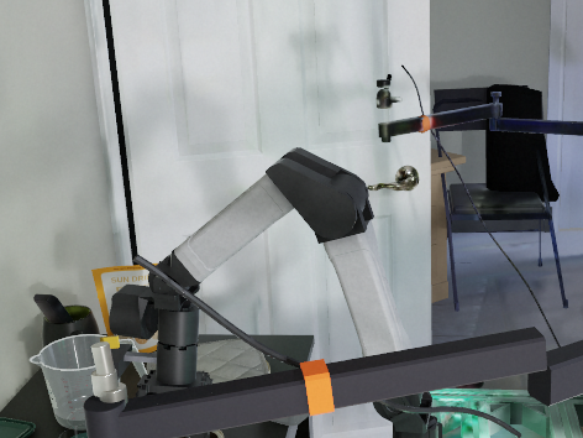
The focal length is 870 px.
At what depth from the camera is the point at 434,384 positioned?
565 millimetres

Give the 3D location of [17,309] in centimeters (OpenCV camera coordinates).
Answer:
(-49.7, 16.5, 156.9)

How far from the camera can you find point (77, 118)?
1.856 m

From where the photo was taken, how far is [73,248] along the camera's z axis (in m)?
1.824

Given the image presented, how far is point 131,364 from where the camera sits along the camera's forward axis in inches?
63.65

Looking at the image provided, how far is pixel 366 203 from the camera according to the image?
1.109 m

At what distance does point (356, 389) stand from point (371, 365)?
0.018 meters

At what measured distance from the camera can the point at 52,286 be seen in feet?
5.633

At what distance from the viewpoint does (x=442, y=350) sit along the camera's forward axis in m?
0.568

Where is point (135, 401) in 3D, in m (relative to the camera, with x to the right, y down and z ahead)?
(-0.099, 0.116, 0.550)

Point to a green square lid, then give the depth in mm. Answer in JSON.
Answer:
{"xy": [0, 437], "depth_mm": 1381}

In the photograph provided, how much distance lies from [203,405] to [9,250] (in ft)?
3.589

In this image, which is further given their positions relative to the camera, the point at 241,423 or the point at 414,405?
the point at 414,405

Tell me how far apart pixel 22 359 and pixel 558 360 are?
3.990ft

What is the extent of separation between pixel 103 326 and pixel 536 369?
5.045 feet

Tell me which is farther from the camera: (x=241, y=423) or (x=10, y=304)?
(x=10, y=304)

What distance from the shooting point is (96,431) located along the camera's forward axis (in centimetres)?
53.5

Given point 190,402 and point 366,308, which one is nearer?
point 190,402
